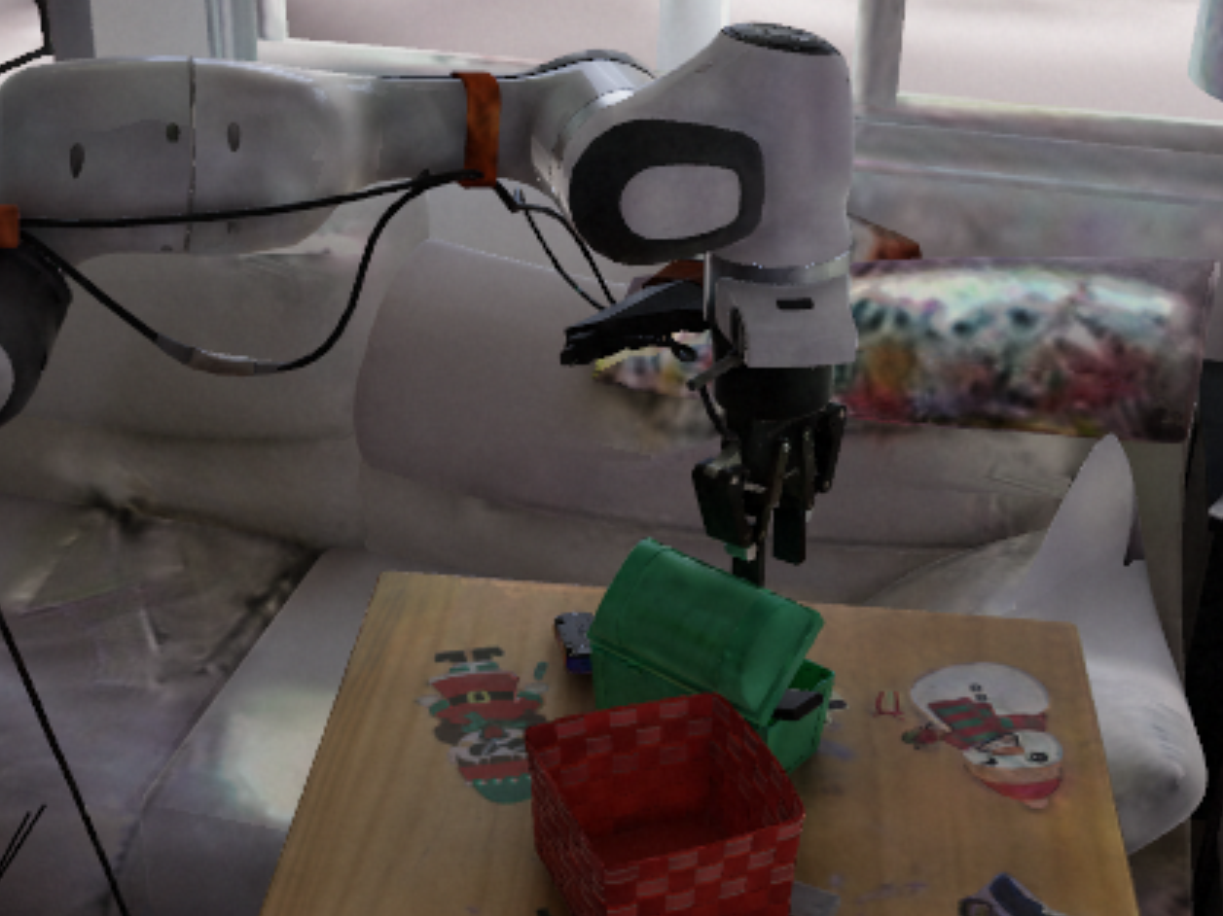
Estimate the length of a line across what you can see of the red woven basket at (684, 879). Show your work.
Real span: about 15.6 cm
Opposite edges: (542, 860), (796, 793)
Apparent span = sqrt((796 - 542)^2 + (860 - 793)^2) = 263 px
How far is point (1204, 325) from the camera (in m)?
2.24
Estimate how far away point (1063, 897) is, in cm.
112.7
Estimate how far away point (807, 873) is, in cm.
114.6
